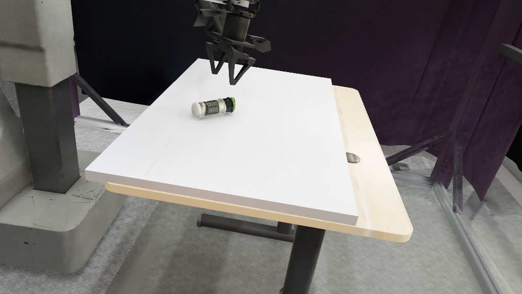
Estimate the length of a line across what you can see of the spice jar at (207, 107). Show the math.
Actual size: about 11.2 cm
Edges: (191, 111), (235, 103)
Apparent size = sqrt((235 - 191)^2 + (111 - 103)^2) = 45 px
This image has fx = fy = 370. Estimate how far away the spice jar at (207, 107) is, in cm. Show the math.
Depth = focal length * actual size / apparent size = 370 * 11.2 / 45 = 92.1 cm
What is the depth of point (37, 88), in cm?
118.1
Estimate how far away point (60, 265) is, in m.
1.269
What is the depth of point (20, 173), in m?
1.332
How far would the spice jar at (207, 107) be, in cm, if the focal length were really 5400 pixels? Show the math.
Depth = focal length * actual size / apparent size = 5400 * 11.2 / 45 = 1344.0 cm
